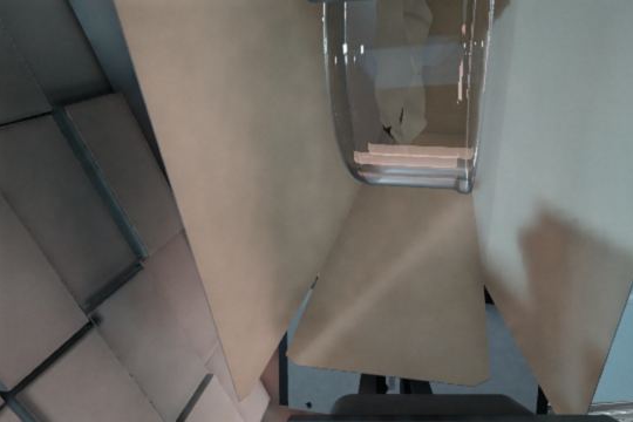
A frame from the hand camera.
the grey rectangular block @ (49, 35) left/right of gripper = left
the point at (101, 210) left/right of gripper = left
the point at (440, 263) left/right of gripper = right
the grey rectangular block @ (49, 35) vertical offset from gripper line, tool frame (cm; count up as positive) = +15.8
fingertip plane to the grey rectangular block @ (49, 35) (cm) = 19.4
